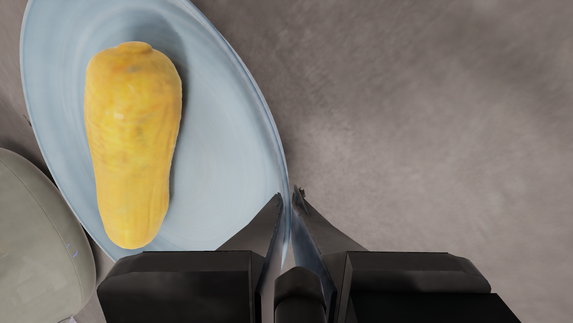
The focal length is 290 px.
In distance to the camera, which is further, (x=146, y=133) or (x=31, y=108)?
(x=31, y=108)

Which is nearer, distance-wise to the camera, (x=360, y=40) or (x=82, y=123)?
(x=360, y=40)

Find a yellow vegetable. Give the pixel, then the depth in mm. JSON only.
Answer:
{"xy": [121, 160], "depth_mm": 138}

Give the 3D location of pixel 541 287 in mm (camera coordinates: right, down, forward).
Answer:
(122, 60, 139)

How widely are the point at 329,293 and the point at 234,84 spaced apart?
0.10 metres

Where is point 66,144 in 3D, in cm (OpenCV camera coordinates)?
(-15.9, -1.2, 21.1)

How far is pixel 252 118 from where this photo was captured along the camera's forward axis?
13.8cm

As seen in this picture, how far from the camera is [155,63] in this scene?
126mm

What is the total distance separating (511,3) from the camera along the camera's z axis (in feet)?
0.36

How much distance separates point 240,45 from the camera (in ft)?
0.56

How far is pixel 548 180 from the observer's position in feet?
0.40

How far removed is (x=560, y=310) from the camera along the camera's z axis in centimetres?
13.9

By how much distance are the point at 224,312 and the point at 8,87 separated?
0.42 metres

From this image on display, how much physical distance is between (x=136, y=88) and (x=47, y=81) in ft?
0.38

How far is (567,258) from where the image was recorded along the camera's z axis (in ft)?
0.42

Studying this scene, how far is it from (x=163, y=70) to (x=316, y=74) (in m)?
0.07

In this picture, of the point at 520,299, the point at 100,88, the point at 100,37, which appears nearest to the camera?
the point at 100,88

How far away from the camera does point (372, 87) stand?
0.14 metres
